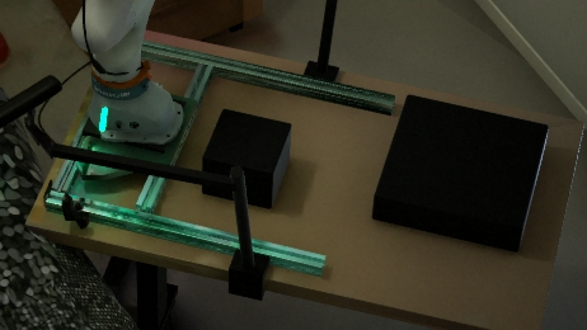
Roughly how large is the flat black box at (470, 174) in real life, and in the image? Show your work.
Real size ≈ 35.1 cm
Endpoints: (387, 155), (534, 189)
Size in the image = √((534 − 387)² + (189 − 155)²) = 151 px
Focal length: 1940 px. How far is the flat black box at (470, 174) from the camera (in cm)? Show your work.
Distance from the camera = focal length × real size ÷ size in the image = 1940 × 35.1 ÷ 151 = 451.0 cm
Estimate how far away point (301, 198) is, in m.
4.557
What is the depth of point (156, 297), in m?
5.037
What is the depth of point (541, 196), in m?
4.600
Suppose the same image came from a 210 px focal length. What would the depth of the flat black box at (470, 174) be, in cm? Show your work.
Distance from the camera = focal length × real size ÷ size in the image = 210 × 35.1 ÷ 151 = 48.8 cm
